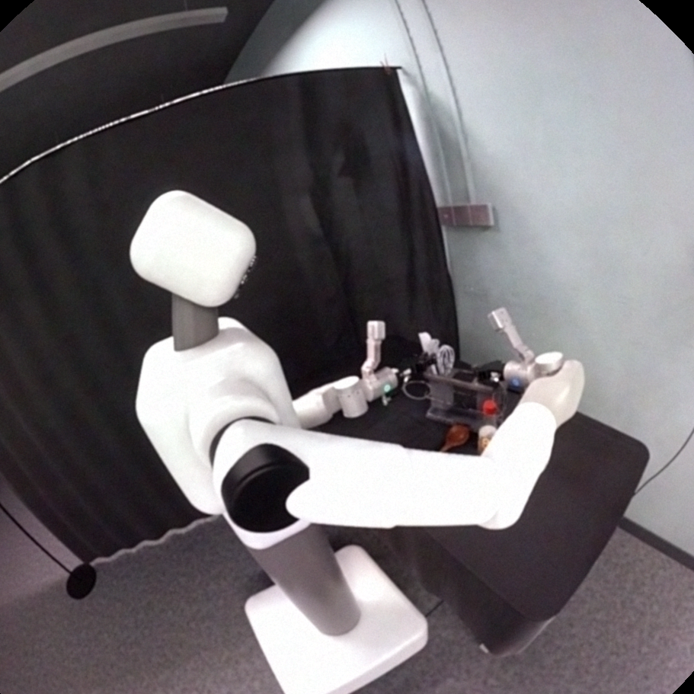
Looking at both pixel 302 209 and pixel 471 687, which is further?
pixel 302 209

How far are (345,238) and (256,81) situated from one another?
31.23 inches

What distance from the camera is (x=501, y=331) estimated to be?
64.1 cm

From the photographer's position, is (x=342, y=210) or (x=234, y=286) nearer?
(x=234, y=286)

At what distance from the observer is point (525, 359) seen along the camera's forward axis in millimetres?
602

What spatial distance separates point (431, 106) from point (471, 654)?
6.978 ft

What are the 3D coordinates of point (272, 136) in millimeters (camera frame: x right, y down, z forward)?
(-285, -833, 1077)

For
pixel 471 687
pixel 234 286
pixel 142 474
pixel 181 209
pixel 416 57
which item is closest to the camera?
pixel 181 209

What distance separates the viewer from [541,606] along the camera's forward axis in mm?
387

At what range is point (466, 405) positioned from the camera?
38.22 inches

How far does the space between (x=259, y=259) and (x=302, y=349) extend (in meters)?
0.47

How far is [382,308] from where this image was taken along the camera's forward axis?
1581mm

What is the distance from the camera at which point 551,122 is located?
28.38 inches

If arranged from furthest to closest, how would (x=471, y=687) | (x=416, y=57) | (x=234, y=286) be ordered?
(x=416, y=57)
(x=471, y=687)
(x=234, y=286)

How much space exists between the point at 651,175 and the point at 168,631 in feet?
8.25

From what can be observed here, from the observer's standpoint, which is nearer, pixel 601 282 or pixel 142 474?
pixel 601 282

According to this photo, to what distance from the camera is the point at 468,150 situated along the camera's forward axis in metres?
1.04

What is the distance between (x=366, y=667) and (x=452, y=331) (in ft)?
4.77

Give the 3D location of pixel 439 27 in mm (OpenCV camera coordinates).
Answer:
(367, -1232, 787)

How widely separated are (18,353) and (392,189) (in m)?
1.78

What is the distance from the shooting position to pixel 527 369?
1.959 feet

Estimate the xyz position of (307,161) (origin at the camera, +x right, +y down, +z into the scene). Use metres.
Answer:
(-0.158, -0.770, 1.196)

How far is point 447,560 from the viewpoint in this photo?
0.58 metres
